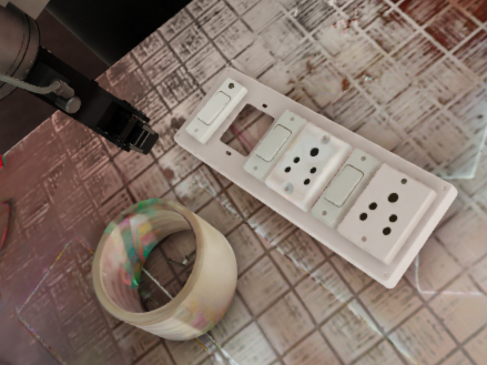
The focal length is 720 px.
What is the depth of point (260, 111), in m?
0.592
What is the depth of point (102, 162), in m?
0.633
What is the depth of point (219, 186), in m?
0.573
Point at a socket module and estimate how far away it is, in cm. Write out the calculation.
Location: (407, 204)
Endpoints: (362, 248), (410, 177)
Size in the image = sqrt((410 - 362)^2 + (248 - 177)^2) = 86 px
Actual size: about 5.7 cm
Distance from the camera = focal length * actual size / size in the image = 720 * 5.7 / 86 = 47.7 cm
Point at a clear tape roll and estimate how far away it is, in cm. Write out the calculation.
Location: (123, 296)
Endpoints: (98, 240), (233, 296)
Size in the image = sqrt((233 - 98)^2 + (296 - 240)^2) = 146 px
Actual size: about 10.8 cm
Distance from the camera = focal length * actual size / size in the image = 720 * 10.8 / 146 = 53.3 cm
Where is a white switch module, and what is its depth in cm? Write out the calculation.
Location: (266, 149)
Endpoints: (252, 175), (297, 114)
Size in the image = sqrt((297 - 252)^2 + (175 - 114)^2) = 76 px
Actual size: about 5.8 cm
Distance from the camera = focal length * actual size / size in the image = 720 * 5.8 / 76 = 54.9 cm
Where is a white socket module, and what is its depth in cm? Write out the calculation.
Location: (306, 178)
Endpoints: (285, 197), (331, 134)
Size in the image = sqrt((331 - 285)^2 + (197 - 134)^2) = 78 px
Actual size: about 5.7 cm
Distance from the camera = focal length * actual size / size in the image = 720 * 5.7 / 78 = 52.6 cm
